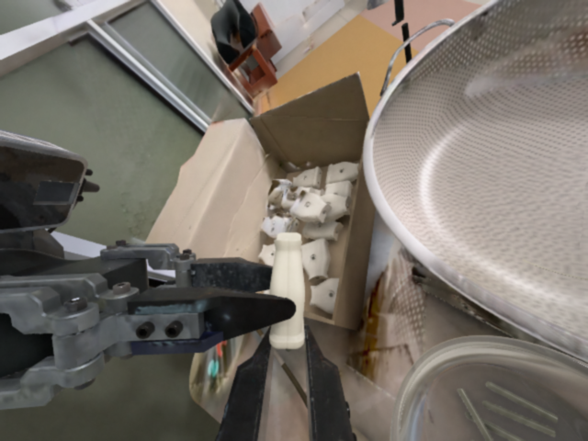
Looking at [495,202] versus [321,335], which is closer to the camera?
[495,202]

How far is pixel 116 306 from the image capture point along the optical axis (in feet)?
0.243

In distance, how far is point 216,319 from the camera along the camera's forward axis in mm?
80

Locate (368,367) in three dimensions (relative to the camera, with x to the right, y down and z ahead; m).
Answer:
(0.066, 0.129, 0.182)

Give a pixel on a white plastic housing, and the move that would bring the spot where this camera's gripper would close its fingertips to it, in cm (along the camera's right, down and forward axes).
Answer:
(288,261), offset (0.0, -4.4, -3.1)

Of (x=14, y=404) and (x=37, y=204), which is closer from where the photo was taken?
(x=14, y=404)

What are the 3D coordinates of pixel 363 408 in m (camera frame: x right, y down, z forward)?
(0.057, 0.155, 0.171)

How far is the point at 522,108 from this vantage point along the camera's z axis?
0.660 ft

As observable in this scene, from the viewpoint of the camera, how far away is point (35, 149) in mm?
90

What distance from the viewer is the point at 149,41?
0.792 meters

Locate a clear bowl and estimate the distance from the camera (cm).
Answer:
(493,359), 12.6 cm

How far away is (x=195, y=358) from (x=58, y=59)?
71.5 cm

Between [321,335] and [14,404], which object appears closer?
[14,404]

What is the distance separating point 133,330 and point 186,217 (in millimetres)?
202

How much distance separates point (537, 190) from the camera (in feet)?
0.547

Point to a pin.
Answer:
[486, 423]

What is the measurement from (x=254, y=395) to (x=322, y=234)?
189 millimetres

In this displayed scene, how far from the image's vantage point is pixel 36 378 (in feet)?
0.210

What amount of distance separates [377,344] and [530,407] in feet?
0.299

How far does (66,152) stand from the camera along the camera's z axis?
10.4 centimetres
